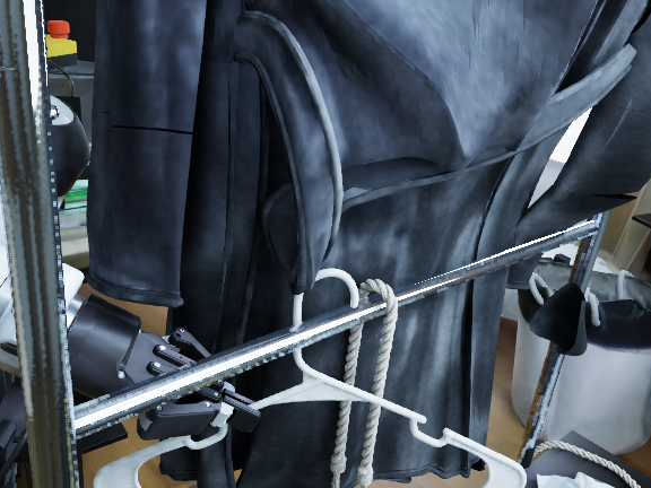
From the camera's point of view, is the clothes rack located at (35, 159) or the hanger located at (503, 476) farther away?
the hanger
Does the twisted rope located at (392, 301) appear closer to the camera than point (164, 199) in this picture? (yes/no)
no
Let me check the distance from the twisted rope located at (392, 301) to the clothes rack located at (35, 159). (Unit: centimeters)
~33.0 cm
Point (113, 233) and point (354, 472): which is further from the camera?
point (354, 472)
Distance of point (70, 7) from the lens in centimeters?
~150.5 cm
